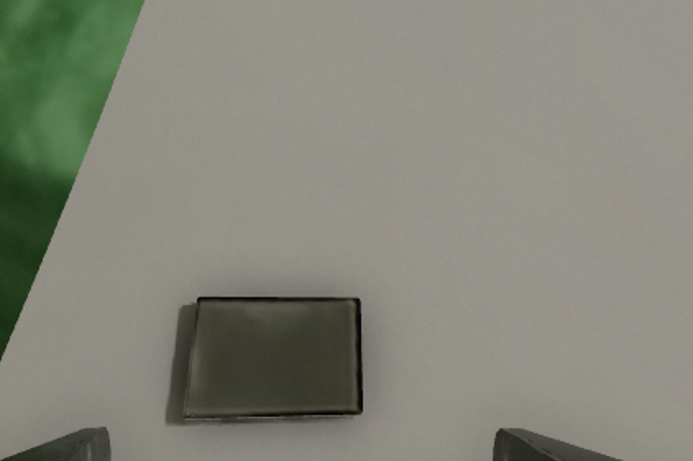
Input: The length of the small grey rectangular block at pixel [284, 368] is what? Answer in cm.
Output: 2.2 cm
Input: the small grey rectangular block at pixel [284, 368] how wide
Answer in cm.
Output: 1.6 cm
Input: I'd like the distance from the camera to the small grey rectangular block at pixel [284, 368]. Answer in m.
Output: 0.129 m
